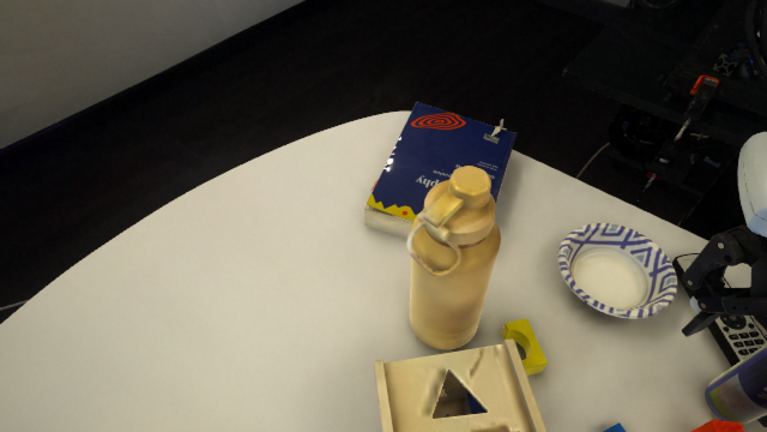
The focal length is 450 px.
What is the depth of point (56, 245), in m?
1.67
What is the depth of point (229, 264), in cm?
68.2
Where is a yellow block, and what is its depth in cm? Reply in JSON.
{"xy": [529, 342], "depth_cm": 56.0}
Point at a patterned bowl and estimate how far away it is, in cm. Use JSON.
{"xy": [647, 275], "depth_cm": 63.1}
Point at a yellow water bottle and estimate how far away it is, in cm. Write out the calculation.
Location: (442, 322)
Endpoints: (411, 269), (487, 290)
Size in the image = √((487 − 411)² + (290 − 269)²) = 79 px
True size ≈ 8.7 cm
Depth = focal length × true size ÷ size in the image = 450 × 8.7 ÷ 79 = 49.6 cm
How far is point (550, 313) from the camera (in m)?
0.61
